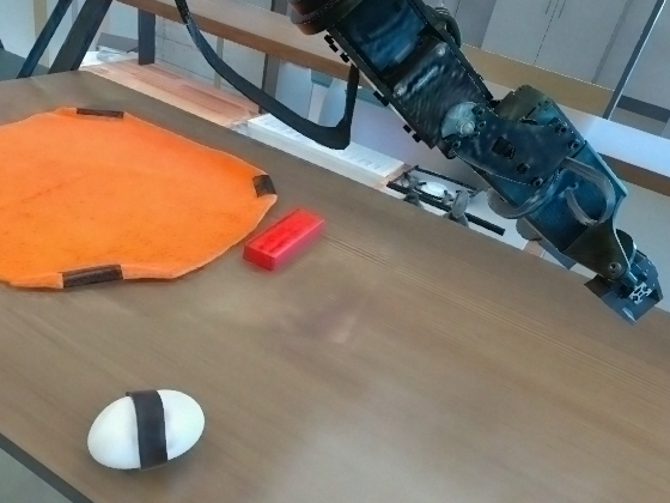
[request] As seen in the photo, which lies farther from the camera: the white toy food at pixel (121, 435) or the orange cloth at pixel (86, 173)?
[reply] orange cloth
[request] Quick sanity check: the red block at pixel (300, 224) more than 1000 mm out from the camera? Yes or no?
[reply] no
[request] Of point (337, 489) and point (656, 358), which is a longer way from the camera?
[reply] point (656, 358)
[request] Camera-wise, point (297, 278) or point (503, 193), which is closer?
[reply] point (503, 193)
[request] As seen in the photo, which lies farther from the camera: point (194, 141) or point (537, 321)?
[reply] point (194, 141)
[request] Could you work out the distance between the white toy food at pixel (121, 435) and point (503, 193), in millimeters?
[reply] 216
